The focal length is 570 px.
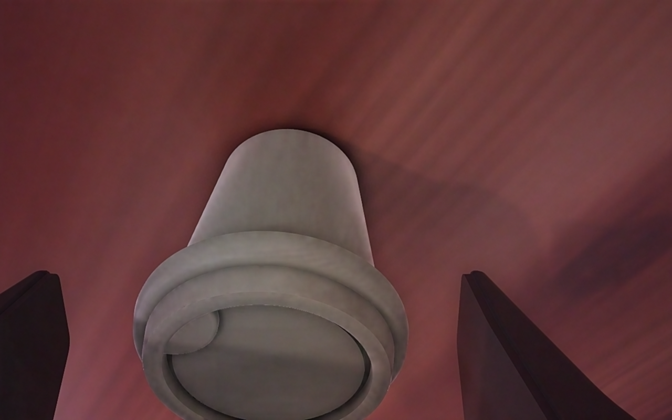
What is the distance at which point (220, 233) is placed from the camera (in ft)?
0.236

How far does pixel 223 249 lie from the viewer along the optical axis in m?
0.064

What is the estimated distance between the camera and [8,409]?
6.5 cm

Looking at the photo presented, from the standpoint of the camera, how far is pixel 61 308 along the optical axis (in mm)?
78

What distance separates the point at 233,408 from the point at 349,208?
0.105ft

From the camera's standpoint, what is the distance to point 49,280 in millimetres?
75

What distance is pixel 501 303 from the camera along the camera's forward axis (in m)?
0.067

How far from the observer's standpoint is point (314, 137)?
9.4cm

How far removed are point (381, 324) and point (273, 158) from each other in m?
0.032

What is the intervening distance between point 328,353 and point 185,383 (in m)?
0.020

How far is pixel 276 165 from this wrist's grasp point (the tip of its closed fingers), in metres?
0.021

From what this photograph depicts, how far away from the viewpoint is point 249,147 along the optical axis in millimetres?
93

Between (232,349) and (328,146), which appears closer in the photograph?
(232,349)

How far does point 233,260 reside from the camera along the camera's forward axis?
0.063 meters

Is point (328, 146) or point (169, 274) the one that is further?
point (328, 146)

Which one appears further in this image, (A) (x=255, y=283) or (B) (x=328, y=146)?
(B) (x=328, y=146)

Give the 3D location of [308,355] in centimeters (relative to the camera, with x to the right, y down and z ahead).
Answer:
(-0.3, 1.8, 7.0)

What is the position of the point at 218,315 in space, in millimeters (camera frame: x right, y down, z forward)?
(-14, 12, 65)

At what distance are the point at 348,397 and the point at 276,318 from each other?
0.058 feet

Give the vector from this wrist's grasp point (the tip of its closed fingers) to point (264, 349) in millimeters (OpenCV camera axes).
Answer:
(2, 3, -10)

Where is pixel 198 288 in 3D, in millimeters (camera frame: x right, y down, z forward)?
(-15, 9, 63)

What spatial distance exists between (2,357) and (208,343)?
23mm

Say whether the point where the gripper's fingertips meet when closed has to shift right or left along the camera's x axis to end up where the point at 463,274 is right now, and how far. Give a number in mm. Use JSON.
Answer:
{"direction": "right", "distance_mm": 27}

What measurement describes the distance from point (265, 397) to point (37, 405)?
28 millimetres
